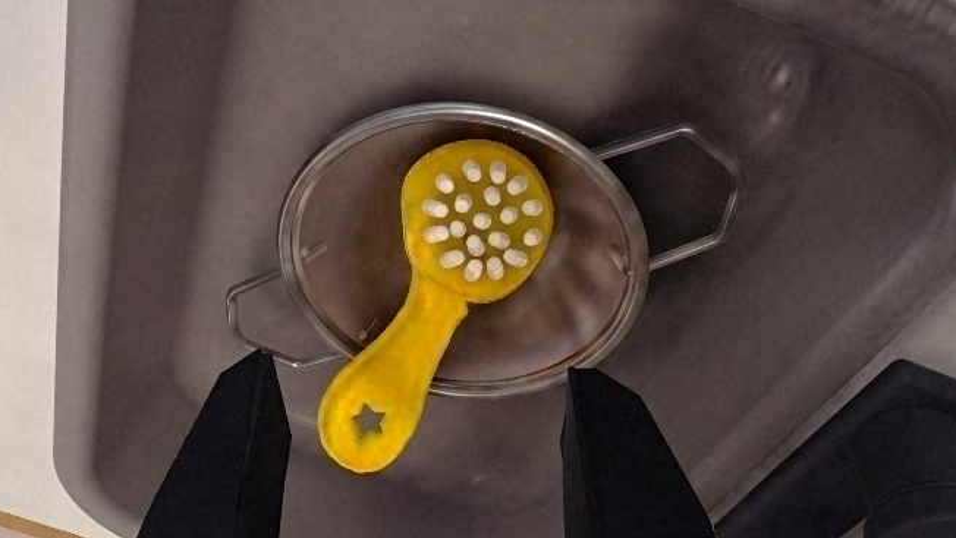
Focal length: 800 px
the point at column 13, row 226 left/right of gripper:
Left
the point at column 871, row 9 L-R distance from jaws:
Right by 2.8 inches
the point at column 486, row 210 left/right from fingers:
Right by 0.5 inches
